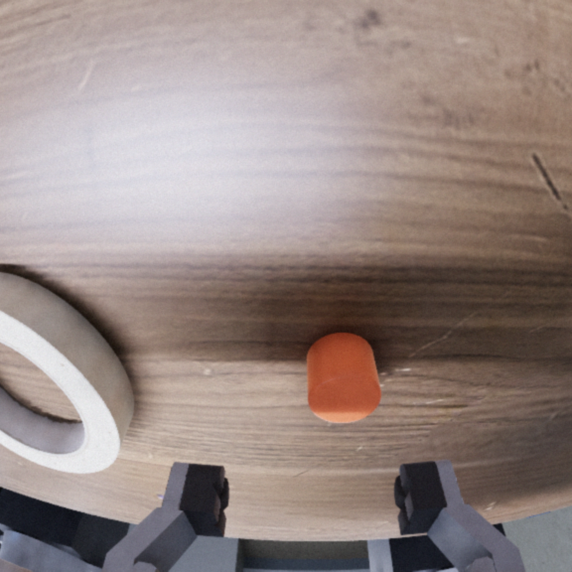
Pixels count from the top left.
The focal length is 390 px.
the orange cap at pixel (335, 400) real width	1.0 in
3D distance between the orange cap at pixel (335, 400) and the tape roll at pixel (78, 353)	3.9 in
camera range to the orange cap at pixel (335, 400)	5.3 in
